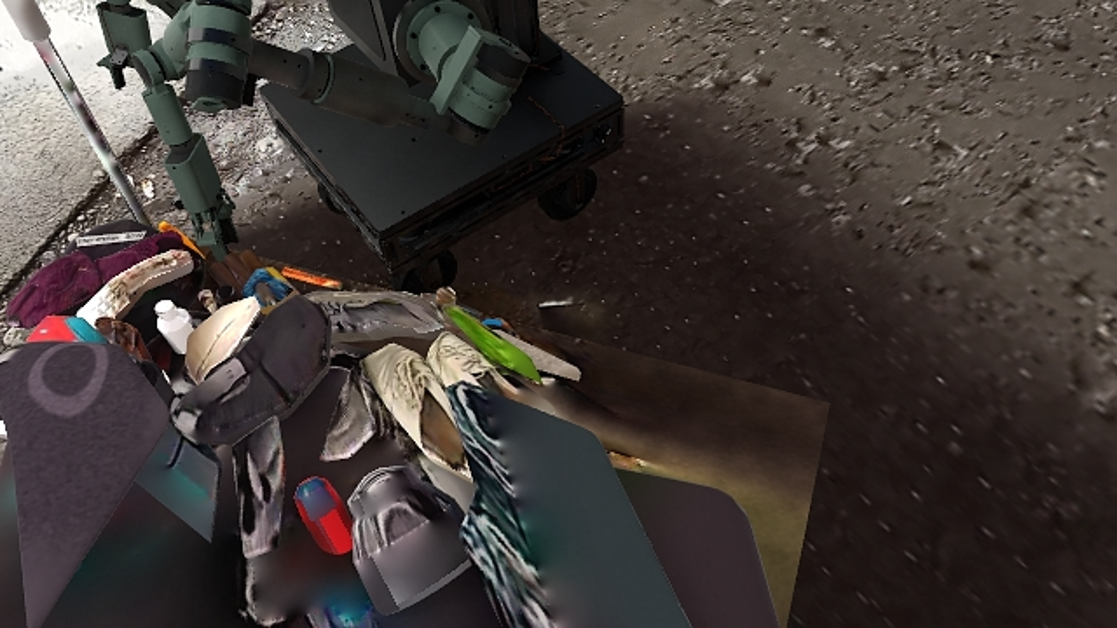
**Can you estimate how wide the grey rounded container at (409, 531) actually is? Report lengths in meters. Round it. Number only.**
0.14

